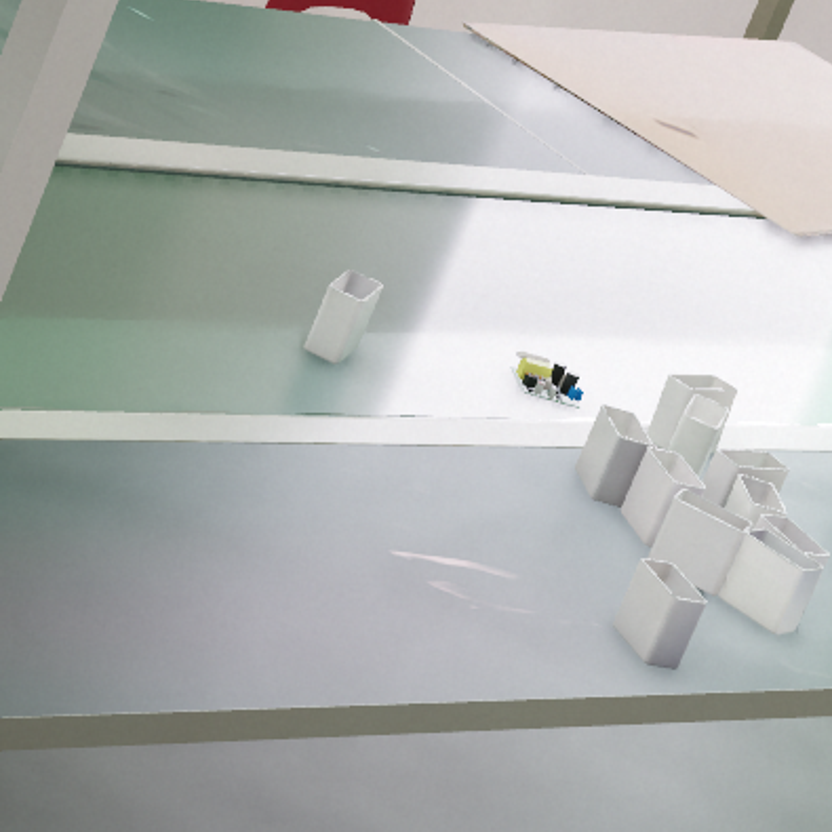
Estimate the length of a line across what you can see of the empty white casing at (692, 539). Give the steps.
Real size ≈ 5.8 cm
Edge pixels: (663, 524), (732, 559)
Apparent size = sqrt((732 - 663)^2 + (559 - 524)^2) = 77 px
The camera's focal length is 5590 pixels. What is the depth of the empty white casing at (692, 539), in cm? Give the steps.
Distance = focal length * real size / apparent size = 5590 * 5.8 / 77 = 421.1 cm
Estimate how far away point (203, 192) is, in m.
4.52
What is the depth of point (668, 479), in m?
4.17
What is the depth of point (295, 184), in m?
4.63
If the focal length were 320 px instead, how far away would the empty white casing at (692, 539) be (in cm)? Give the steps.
Distance = focal length * real size / apparent size = 320 * 5.8 / 77 = 24.1 cm
